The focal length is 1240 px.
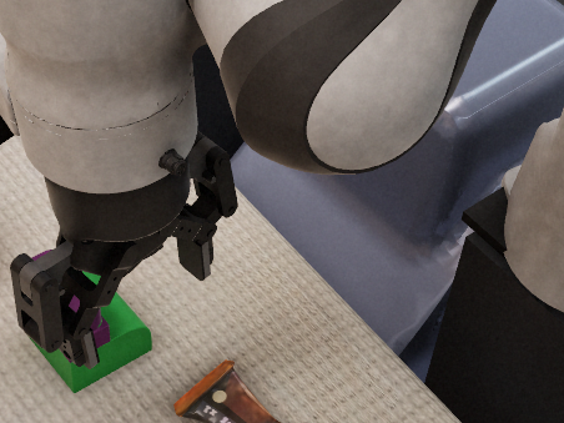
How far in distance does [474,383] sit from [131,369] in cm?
33.1

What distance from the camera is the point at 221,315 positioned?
0.899m

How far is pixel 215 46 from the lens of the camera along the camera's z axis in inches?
21.17

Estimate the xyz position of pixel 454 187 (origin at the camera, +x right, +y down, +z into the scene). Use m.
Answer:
(0.154, -0.021, 1.104)

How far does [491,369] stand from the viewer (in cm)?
102.4

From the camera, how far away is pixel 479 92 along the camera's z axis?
1.056 m

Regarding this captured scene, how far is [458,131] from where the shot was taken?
105.1 centimetres

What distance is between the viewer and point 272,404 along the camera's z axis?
0.851 m

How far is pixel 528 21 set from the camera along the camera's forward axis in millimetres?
1120

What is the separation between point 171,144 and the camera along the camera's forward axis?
0.610 meters

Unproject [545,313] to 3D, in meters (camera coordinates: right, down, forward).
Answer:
(0.199, 0.077, 0.928)

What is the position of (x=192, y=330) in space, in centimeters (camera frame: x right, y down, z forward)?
(-6.3, 8.4, 88.9)

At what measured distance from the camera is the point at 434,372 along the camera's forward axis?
3.605 ft

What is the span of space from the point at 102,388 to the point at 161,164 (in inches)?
11.31
